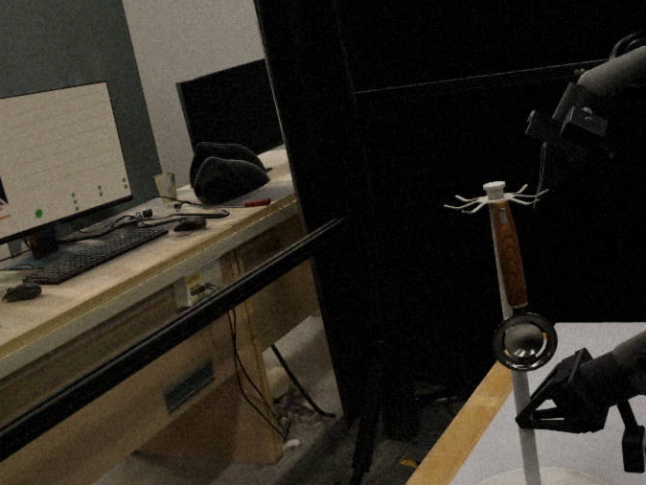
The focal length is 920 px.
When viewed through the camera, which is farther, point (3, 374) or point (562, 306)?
point (562, 306)

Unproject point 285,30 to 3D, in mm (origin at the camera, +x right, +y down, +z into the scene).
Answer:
(-107, -600, 2595)

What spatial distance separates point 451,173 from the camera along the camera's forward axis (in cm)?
266.9

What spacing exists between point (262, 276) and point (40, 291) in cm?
53.2

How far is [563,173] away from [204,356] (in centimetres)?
163.9

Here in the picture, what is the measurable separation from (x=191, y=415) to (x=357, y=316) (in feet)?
1.98

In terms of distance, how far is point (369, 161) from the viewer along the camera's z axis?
248.3 centimetres

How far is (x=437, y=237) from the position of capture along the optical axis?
2806 mm

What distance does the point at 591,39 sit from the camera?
2.35 meters

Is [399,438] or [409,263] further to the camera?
[409,263]

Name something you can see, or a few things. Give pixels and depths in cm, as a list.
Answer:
- egg separator [525,345]: 105.9 cm

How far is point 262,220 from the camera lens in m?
2.66

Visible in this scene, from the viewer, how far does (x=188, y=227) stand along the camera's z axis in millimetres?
2557

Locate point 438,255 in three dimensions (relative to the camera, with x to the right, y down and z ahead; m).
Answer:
(0.355, 0.040, 2.826)

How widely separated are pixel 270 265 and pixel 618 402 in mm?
1224

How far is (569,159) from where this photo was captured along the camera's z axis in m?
1.02

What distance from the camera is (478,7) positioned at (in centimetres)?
244.7
